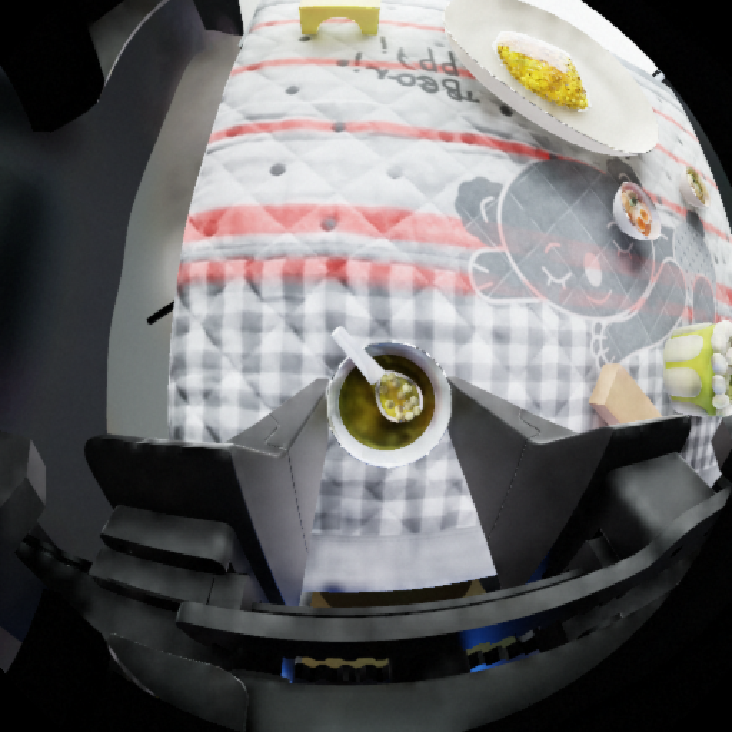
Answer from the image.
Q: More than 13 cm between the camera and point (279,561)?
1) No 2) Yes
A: 1
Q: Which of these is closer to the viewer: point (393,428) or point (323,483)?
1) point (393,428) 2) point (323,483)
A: 1
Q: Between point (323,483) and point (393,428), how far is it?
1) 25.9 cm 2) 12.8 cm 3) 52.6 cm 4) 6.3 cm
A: 4
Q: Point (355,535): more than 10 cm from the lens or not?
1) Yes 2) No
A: 1
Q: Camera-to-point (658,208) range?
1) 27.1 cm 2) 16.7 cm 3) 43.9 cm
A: 2
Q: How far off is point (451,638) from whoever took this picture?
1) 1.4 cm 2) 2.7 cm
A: 2
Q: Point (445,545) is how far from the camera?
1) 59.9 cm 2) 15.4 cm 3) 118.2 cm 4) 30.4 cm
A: 2
